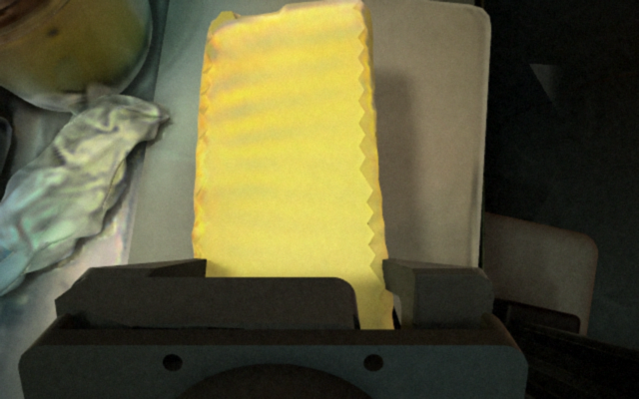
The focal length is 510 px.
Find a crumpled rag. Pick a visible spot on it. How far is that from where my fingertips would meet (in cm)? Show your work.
Where the fingertips would meet: pixel (296, 271), depth: about 20.6 cm
Crumpled rag: pixel (56, 198), depth: about 27.8 cm
Forward = object depth - fingertip depth = 27.8 - 20.6 = 7.2 cm
Right of the fingertips: about -13.6 cm
Down from the fingertips: about -3.0 cm
Total distance = sqrt(forward^2 + right^2 + down^2) = sqrt(7.2^2 + (-13.6)^2 + (-3.0)^2) = 15.7 cm
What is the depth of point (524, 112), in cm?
116.6
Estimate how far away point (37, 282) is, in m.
0.294
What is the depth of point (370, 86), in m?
0.187
